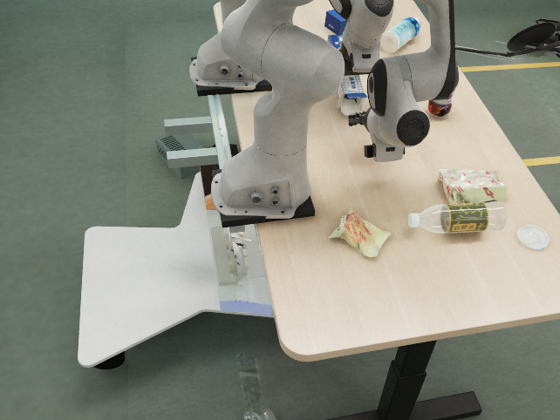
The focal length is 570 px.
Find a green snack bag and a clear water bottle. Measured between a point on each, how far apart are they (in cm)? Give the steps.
Green snack bag: pixel (367, 242), depth ≈ 120.0 cm
Clear water bottle: pixel (463, 223), depth ≈ 121.7 cm
Gap across the image ≈ 21.1 cm
Depth gap = 121.7 − 120.0 = 1.7 cm
Distance = √(gap across the image² + depth gap²) = √(21.1² + 1.7²) = 21.2 cm
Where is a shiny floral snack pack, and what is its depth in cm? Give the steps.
Location: (479, 188)
Edges: (443, 186), (505, 186)
Size in pixels = 505 − 443 = 62 px
True size ≈ 14.3 cm
Depth = focal length × true size / size in pixels = 570 × 14.3 / 62 = 131.5 cm
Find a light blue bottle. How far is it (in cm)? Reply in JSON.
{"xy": [409, 25], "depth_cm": 176.6}
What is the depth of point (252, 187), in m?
1.187
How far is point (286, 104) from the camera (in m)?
1.036
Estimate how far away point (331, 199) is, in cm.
129.9
